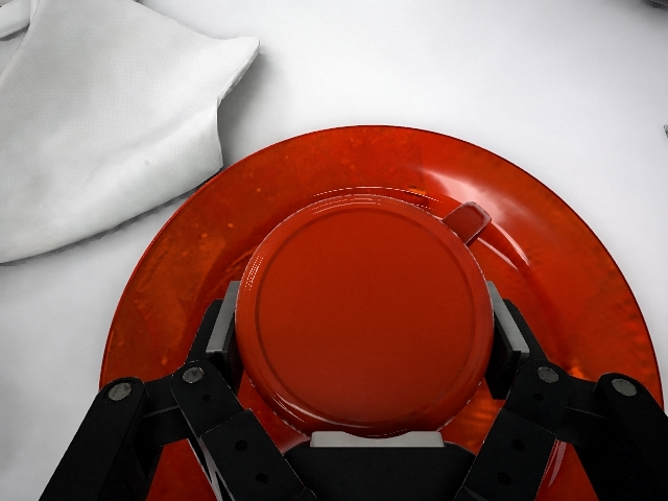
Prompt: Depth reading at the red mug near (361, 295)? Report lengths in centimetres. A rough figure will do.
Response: 13 cm

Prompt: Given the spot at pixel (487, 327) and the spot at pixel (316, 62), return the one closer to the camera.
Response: the spot at pixel (487, 327)

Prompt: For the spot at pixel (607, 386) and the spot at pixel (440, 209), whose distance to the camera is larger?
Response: the spot at pixel (440, 209)

